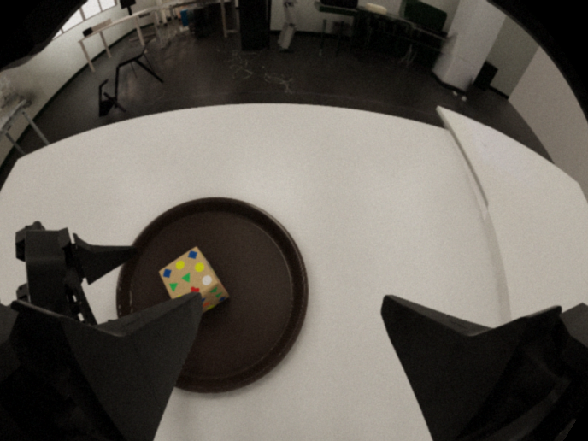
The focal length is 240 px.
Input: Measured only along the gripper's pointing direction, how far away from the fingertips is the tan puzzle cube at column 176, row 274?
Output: around 138 mm
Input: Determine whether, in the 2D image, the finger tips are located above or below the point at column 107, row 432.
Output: above
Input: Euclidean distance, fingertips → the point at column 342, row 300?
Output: around 214 mm
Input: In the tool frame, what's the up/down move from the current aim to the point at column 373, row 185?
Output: up by 60 mm
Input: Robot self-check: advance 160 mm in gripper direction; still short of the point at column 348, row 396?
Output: no
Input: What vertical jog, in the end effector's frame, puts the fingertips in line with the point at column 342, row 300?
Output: down by 92 mm
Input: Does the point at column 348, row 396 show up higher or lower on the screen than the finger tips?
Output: lower
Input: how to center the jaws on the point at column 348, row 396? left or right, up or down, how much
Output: right by 79 mm; down by 194 mm
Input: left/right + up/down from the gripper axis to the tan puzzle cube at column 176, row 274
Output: left by 124 mm; down by 40 mm
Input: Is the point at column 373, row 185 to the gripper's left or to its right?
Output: right
